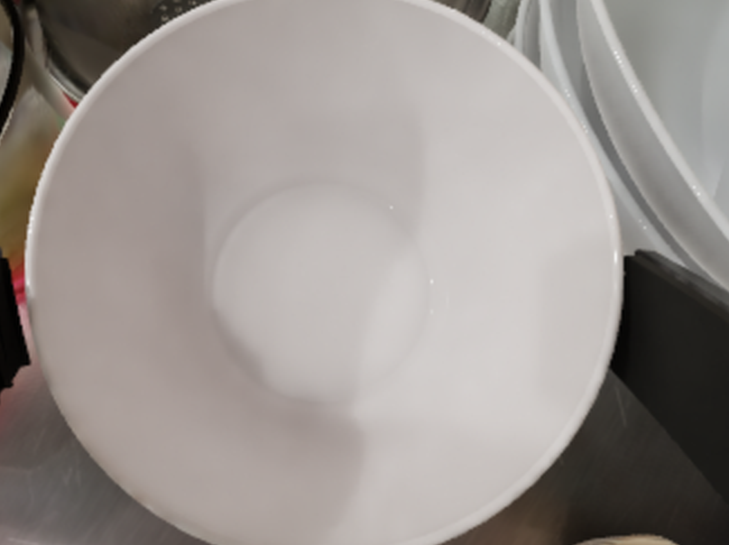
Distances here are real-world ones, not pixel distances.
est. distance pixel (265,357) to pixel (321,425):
19 millimeters.
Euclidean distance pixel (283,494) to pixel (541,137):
75 millimeters.
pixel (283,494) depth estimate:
88 millimeters.
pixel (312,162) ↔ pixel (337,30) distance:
34 millimeters.
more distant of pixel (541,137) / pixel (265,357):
Pixel (265,357).
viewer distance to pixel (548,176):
96 millimeters.
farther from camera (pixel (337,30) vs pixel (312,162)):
Pixel (312,162).
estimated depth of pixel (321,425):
112 millimeters.
